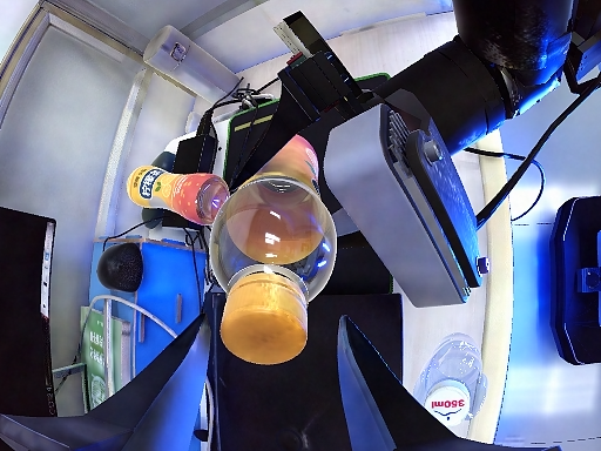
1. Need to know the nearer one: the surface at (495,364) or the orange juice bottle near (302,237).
The orange juice bottle near (302,237).
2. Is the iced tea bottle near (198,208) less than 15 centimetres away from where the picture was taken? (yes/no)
No.
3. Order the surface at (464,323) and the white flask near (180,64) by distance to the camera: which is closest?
The surface at (464,323).
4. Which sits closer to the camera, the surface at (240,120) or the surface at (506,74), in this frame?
The surface at (506,74).
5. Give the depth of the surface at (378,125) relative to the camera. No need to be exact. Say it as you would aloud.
Seven centimetres.
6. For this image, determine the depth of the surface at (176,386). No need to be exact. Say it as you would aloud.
Seven centimetres.
